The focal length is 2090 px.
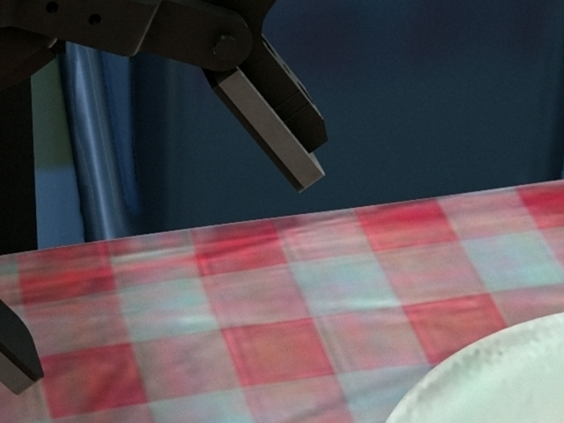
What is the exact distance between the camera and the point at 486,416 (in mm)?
637

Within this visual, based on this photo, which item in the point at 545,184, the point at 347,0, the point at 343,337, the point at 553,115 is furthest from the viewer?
the point at 553,115

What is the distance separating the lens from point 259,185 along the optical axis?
92.3 cm

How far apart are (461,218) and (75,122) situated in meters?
0.267

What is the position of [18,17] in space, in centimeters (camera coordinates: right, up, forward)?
(-5.0, 3.7, 39.8)

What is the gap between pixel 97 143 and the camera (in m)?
0.958

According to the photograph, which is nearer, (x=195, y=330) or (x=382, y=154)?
(x=195, y=330)

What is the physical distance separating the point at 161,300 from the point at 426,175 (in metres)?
0.266

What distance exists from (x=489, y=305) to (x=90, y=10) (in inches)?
13.09

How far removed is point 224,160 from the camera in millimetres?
911

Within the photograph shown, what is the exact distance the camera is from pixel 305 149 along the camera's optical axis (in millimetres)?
448

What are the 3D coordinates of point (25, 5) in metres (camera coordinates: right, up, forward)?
(-0.049, 0.039, 0.397)

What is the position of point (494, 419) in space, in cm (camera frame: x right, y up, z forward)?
(6.5, -6.3, 63.7)

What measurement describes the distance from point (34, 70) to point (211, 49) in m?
0.036

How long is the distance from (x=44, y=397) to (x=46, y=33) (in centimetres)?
27.7

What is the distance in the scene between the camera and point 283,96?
1.439ft

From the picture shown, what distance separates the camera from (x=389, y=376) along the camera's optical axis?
2.217 feet

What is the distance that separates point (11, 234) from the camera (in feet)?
2.868

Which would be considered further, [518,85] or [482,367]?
[518,85]

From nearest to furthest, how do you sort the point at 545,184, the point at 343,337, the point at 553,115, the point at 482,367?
the point at 482,367
the point at 343,337
the point at 545,184
the point at 553,115

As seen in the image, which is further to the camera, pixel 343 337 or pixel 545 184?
pixel 545 184

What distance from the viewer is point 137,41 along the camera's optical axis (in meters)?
0.410
